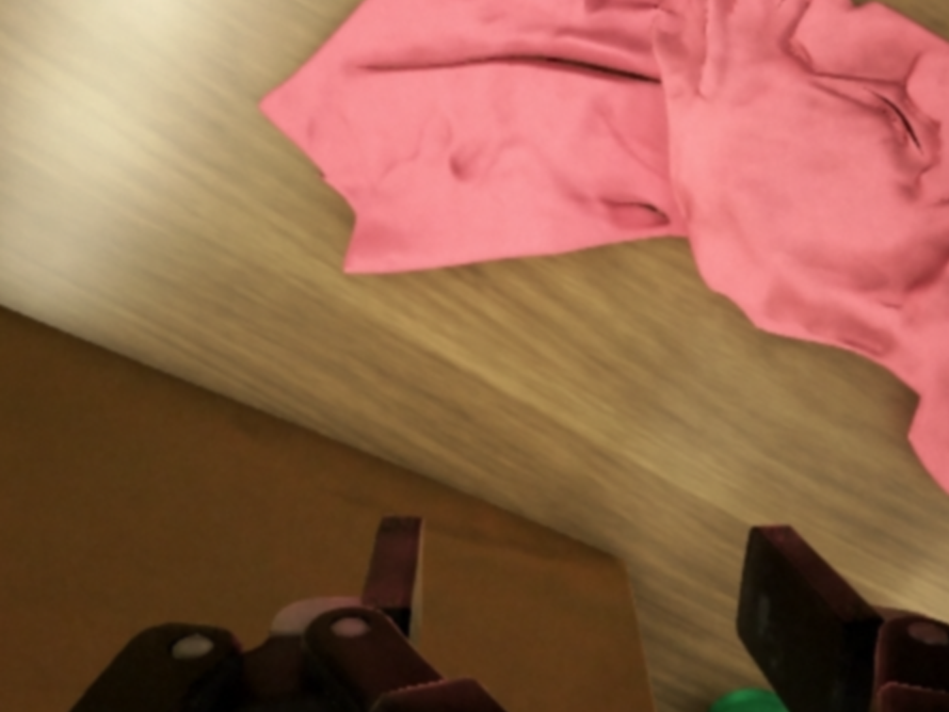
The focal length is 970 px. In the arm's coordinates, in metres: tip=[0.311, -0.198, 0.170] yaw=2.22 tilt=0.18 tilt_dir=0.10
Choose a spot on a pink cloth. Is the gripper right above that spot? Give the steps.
Pink cloth: pixel (787, 165)
Spot straight below the gripper: (544, 213)
Gap right in the picture ≈ 0.094 m
Gap up in the picture ≈ 0.026 m
Picture right, in the arm's axes = (cos(yaw), sin(yaw)) = (cos(2.22), sin(2.22)) = (-0.605, 0.797)
Picture up, in the arm's axes = (-sin(yaw), cos(yaw)) = (-0.797, -0.605)
Move = gap right * picture right + gap up * picture up = 0.094 * (-0.605, 0.797) + 0.026 * (-0.797, -0.605) = (-0.078, 0.059) m
Target = tip + move = (0.311, -0.198) + (-0.078, 0.059) = (0.233, -0.139) m
Length of the move = sqrt((-0.078)^2 + 0.059^2) = 0.098 m
Lined up (within 0.02 m)? 0.098 >= 0.02, so no
